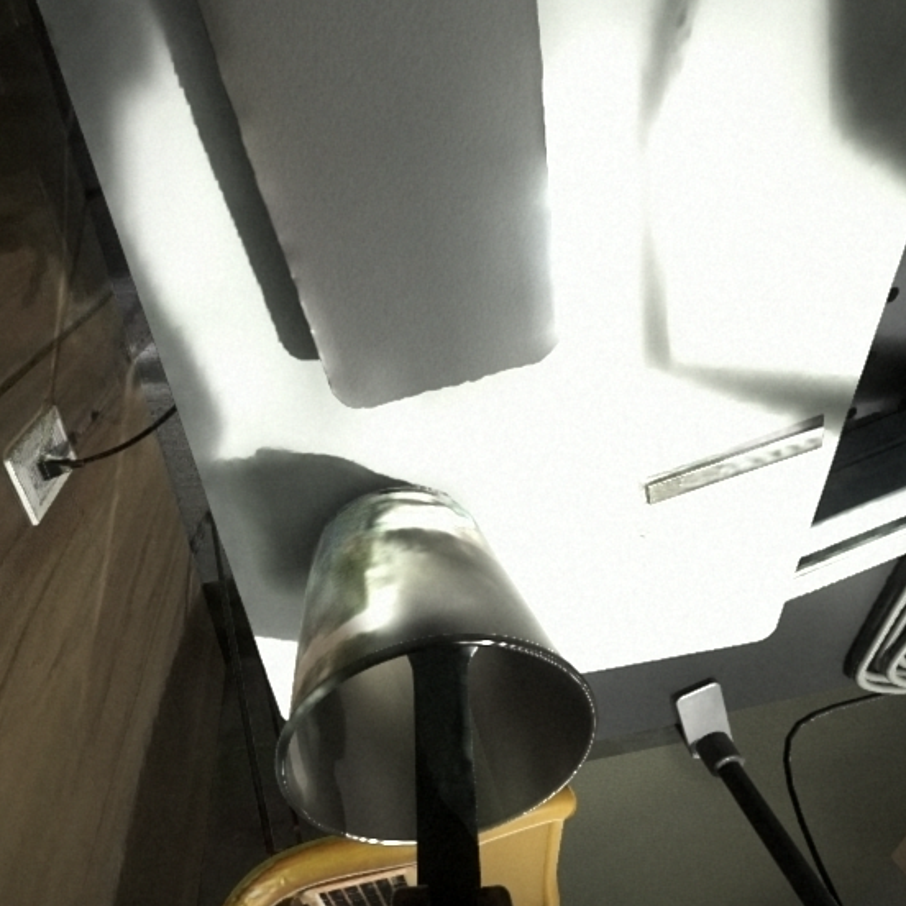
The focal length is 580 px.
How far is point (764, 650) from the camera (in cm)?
34.7
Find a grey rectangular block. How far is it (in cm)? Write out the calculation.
Position in the image: (435, 56)
Opposite edges: (256, 182), (547, 158)
Size in pixels = √((547 − 256)² + (182 − 158)²) = 292 px
Physical size ≈ 5.3 cm
Distance = focal length × physical size ÷ size in pixels = 580 × 5.3 ÷ 292 = 10.5 cm
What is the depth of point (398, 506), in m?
0.160
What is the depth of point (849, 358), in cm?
17.2
